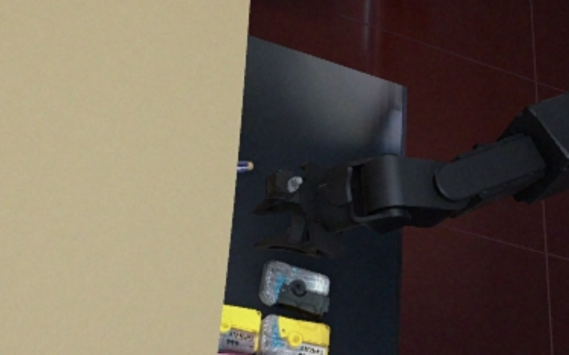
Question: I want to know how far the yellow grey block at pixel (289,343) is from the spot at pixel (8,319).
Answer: 588 mm

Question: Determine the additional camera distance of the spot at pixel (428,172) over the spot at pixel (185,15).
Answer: 307 mm

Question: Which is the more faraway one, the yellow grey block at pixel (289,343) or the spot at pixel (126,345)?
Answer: the yellow grey block at pixel (289,343)

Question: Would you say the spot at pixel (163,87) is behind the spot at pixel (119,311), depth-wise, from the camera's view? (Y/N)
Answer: Y

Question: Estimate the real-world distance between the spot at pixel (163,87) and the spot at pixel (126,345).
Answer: 169 mm

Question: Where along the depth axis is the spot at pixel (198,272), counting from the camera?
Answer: 443 mm

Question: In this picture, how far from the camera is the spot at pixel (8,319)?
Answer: 391 mm

